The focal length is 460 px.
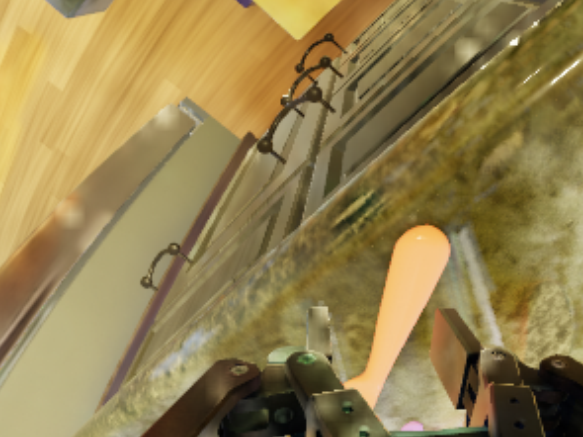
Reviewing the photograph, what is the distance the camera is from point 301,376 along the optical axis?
0.361 feet

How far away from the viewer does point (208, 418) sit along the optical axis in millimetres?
93

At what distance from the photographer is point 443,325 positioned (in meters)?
0.15

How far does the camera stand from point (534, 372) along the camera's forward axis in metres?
0.12

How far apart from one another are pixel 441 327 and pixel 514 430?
75 mm

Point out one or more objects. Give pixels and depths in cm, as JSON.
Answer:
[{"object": "orange plastic knife", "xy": [425, 256], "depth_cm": 17.9}]

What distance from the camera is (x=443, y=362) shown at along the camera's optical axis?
0.15 meters

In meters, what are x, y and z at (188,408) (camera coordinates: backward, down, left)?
(-0.096, 0.043, 0.024)

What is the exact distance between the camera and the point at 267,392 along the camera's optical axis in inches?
4.43

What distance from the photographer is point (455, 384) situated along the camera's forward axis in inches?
5.28

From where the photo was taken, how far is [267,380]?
0.12 metres

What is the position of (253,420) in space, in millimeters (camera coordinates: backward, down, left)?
(-114, 54, 10)
